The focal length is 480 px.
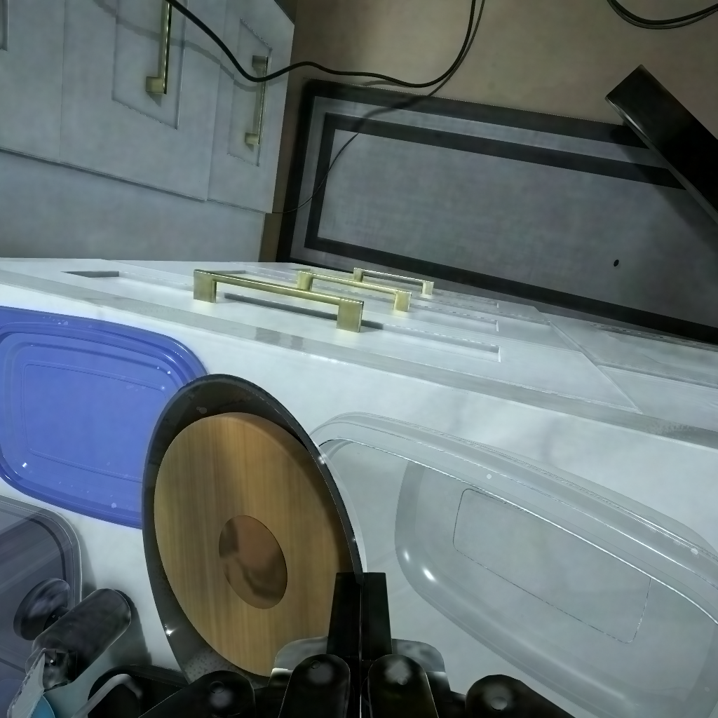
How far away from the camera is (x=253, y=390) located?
0.161 meters

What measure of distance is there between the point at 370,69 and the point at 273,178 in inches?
13.57

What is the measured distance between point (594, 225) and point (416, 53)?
54.3 centimetres

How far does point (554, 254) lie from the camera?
1.057 meters

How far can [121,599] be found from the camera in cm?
29.4

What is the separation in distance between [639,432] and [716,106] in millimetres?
1071

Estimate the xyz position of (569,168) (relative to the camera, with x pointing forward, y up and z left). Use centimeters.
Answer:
(102.1, 40.3, -44.6)

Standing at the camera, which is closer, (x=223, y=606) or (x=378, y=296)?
(x=223, y=606)

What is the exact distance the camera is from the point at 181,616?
0.693 feet

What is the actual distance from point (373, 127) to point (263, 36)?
1.017 ft

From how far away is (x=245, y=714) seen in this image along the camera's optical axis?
8.8 centimetres

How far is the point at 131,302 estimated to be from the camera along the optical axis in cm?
29.1

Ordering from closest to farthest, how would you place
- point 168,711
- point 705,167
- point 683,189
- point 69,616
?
1. point 168,711
2. point 69,616
3. point 705,167
4. point 683,189

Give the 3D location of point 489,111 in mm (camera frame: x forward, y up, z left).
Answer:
(1043, 534, -281)

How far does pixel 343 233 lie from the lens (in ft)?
3.851

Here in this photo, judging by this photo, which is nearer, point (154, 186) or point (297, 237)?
point (154, 186)

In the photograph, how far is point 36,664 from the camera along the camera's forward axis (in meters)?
0.241

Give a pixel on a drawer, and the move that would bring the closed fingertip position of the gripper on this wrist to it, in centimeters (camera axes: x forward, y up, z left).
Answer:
(237, 139), offset (75.0, 47.8, 22.5)
